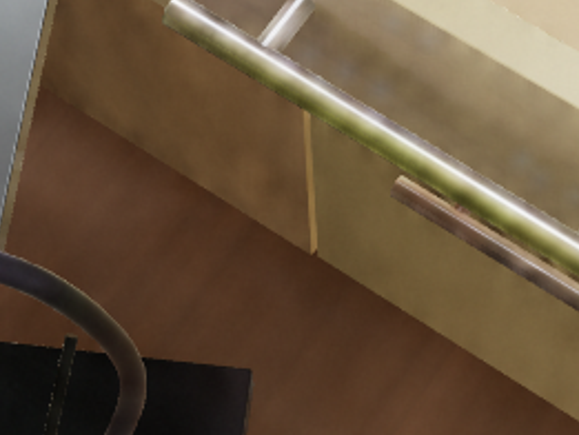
Along the viewing direction, how far away is the spot at pixel <131, 120> (meters)? Number only.

1.49

Along the viewing direction, how far away is the spot at pixel <267, 16> (meters)? Number only.

0.85

Along the viewing direction, how far away is the spot at pixel <65, 218> (meters)? Number only.

1.61

Along the viewing direction, how far away is the spot at pixel <296, 314> (meters)? Number only.

1.57

Along the viewing direction, how far away is the spot at pixel <431, 109> (meters)? Number only.

0.83

Along the viewing direction, how far away is the spot at pixel <189, 280> (meters)? Number only.

1.59

Can you tell how far the spot at pixel <336, 243> is from the camera (meters)? Number only.

1.45

